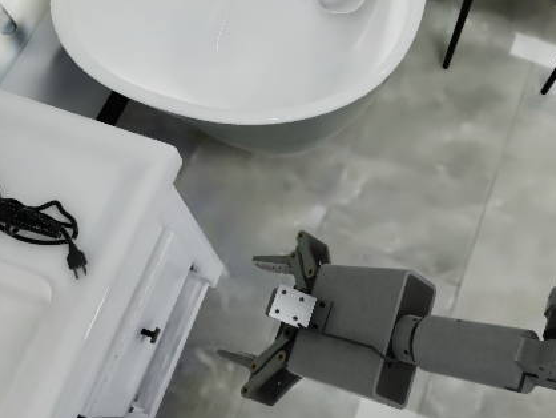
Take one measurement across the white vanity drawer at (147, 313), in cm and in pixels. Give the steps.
Actual size ≈ 29.6 cm
Opposite edges: (101, 417), (180, 242)
Size in pixels = sqrt((180 - 101)^2 + (417 - 242)^2) = 192 px
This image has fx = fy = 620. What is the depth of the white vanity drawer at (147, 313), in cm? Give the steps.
Depth = focal length * actual size / size in pixels = 620 * 29.6 / 192 = 95.6 cm
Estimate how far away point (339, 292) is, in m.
0.50
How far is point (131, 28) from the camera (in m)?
1.34
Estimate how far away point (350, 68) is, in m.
1.64
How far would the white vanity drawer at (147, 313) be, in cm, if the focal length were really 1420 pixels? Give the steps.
Depth = focal length * actual size / size in pixels = 1420 * 29.6 / 192 = 218.9 cm
